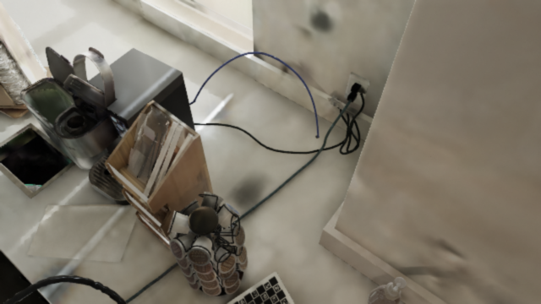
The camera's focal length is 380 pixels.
Camera-to-point at (389, 136) range? Answer in a sentence.
Answer: Seen from the camera, the point at (389, 136) lies at a depth of 68.1 centimeters.
distance camera the point at (110, 142)
Answer in a sentence.
Answer: The point at (110, 142) is at a depth of 109.1 centimeters.
Determine the distance from the flat rectangular sheet at (73, 226) to the coffee pod carousel at (204, 220). Answer in a sentence.
Answer: The estimated distance from the coffee pod carousel at (204, 220) to the flat rectangular sheet at (73, 226) is 59.0 centimeters.
Report the point-to-point distance between the point at (43, 55) and the point at (110, 142). Answer in a sentence.
Answer: The straight-line distance between the point at (43, 55) and the point at (110, 142) is 83.5 centimeters.
